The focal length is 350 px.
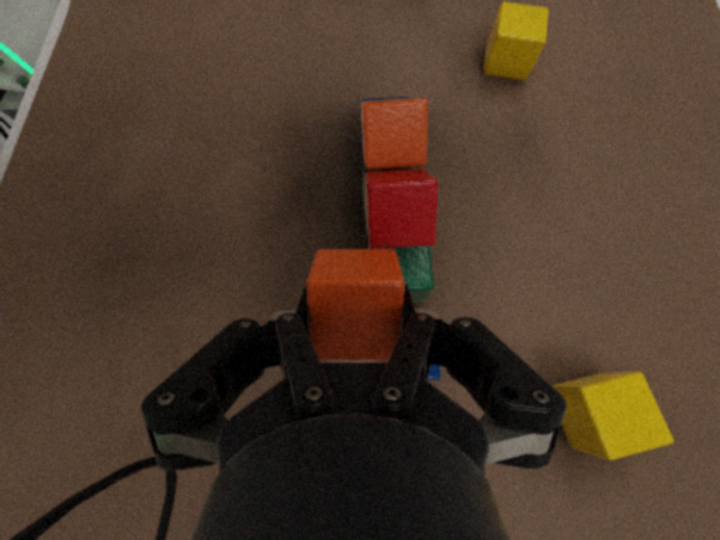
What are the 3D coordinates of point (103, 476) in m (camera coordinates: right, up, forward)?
(-0.207, -0.166, 0.285)

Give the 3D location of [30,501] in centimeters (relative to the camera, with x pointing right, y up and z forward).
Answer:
(-26.2, -18.4, 28.1)

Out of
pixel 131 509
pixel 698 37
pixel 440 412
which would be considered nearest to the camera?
pixel 440 412

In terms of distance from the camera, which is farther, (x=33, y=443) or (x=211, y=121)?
(x=211, y=121)

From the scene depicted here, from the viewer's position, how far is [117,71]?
0.415 m

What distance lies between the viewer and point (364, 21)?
430mm

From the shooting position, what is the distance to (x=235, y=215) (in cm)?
35.4

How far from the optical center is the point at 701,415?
0.289 m

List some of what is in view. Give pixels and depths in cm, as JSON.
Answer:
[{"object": "red block", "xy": [391, 217], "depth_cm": 25.1}, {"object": "yellow block", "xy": [627, 429], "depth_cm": 24.3}, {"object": "orange block", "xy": [383, 145], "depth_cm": 27.5}]

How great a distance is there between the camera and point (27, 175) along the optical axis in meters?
0.374

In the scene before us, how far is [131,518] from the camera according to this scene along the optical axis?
276 millimetres

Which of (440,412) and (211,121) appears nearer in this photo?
(440,412)

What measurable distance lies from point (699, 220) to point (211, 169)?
48.8cm

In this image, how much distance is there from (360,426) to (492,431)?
62mm

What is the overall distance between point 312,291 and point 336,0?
0.438 metres

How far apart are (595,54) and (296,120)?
352mm

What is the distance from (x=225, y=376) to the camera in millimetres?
141

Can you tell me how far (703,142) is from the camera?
0.368 metres
